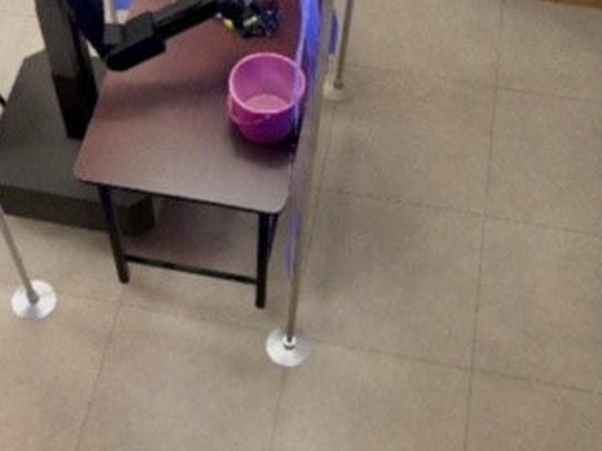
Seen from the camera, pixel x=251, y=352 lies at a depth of 3.20 m.
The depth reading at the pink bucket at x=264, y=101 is 2.78 m.
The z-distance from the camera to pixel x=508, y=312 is 3.34 m.
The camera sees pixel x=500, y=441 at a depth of 3.10 m.
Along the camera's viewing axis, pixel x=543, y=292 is 3.38 m out.
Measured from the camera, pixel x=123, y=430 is 3.04 m away.
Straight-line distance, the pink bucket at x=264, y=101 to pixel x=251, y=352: 0.89 m.
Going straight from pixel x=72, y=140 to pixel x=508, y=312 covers 1.61 m.
